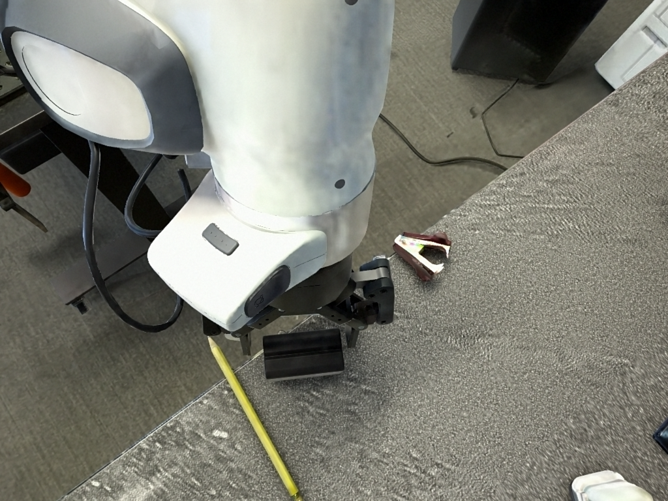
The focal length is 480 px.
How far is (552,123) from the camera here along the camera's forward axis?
1.61 m

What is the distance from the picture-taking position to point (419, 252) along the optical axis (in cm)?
51.7

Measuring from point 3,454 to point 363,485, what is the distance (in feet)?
3.87

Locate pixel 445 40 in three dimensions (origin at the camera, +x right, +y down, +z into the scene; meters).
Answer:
(0.386, -0.729, 1.677)

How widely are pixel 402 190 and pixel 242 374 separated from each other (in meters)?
1.11

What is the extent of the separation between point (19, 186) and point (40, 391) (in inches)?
28.92

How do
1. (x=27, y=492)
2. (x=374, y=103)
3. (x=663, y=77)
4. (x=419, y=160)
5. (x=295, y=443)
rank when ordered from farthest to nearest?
(x=419, y=160) > (x=27, y=492) > (x=663, y=77) > (x=295, y=443) > (x=374, y=103)

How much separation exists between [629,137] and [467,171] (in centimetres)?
95.2

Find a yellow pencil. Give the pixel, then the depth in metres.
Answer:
[282, 471], 0.449 metres

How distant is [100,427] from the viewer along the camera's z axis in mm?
1245

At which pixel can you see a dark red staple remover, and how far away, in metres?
(439, 240), 0.504 metres

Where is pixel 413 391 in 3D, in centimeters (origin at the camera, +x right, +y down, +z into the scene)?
(8.0, 14.1, 48.5)

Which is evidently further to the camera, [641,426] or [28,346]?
[28,346]

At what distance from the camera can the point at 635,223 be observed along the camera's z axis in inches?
21.94

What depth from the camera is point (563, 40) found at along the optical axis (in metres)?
1.45

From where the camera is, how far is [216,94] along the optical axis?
0.633ft

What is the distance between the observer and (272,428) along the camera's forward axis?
0.47 m

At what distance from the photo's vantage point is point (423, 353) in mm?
497

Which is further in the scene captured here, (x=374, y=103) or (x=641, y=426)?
(x=641, y=426)
